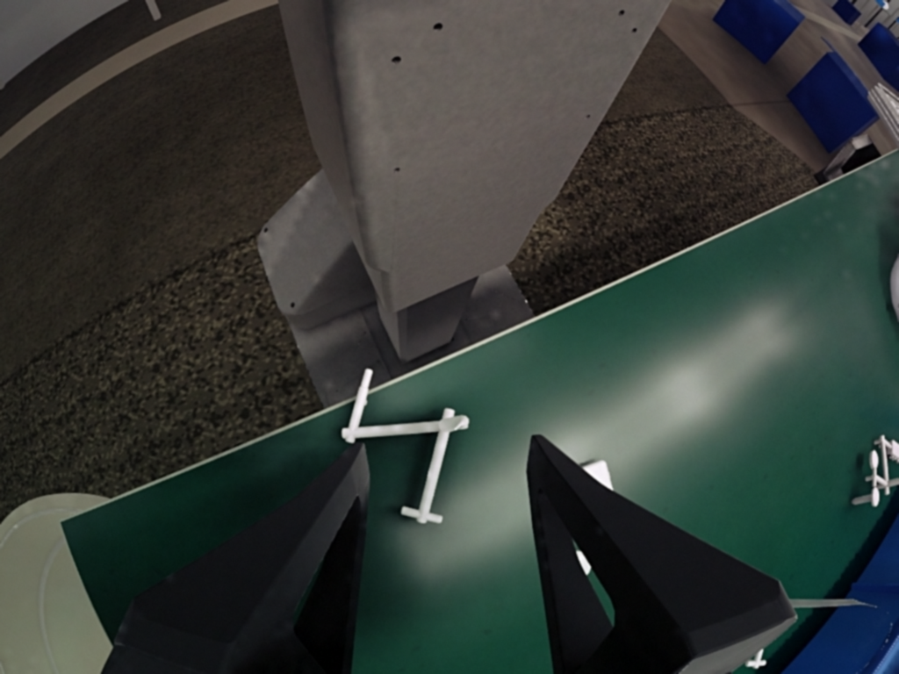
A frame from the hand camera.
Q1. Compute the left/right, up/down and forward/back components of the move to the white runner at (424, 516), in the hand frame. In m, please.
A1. Looks like 0.009m to the left, 0.057m down and 0.024m forward.

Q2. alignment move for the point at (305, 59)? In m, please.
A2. Adjust 0.075m to the left and 0.133m up.

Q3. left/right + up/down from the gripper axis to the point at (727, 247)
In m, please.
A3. The in-plane displacement from the gripper axis to the point at (727, 247) amounts to 0.184m to the right and 0.030m up.

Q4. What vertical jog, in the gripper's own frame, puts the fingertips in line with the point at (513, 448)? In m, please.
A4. The gripper's vertical error to the point at (513, 448), expressed in its own frame, is 0.046m down.

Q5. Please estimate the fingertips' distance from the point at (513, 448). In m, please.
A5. About 0.076m.

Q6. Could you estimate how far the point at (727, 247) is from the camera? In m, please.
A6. Estimated at 0.222m.

